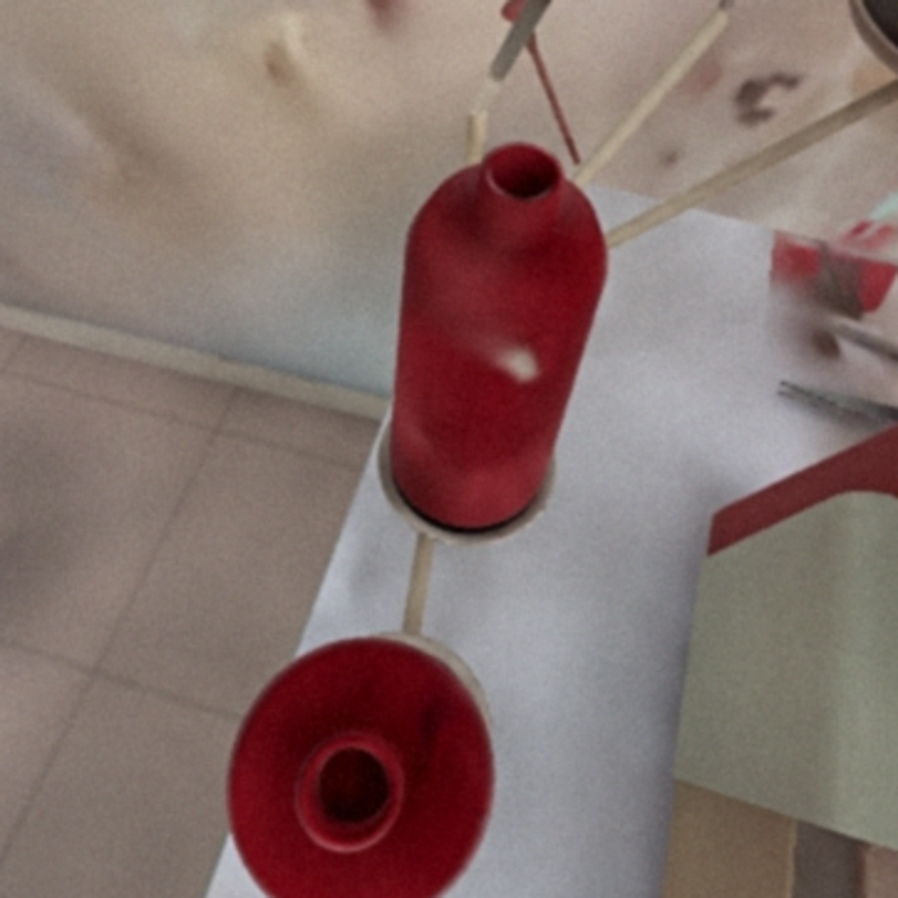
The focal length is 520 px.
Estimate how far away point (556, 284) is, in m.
0.121
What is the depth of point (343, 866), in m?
0.099
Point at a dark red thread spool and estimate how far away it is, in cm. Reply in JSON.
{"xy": [460, 385], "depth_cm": 14.6}
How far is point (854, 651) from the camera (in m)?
0.196
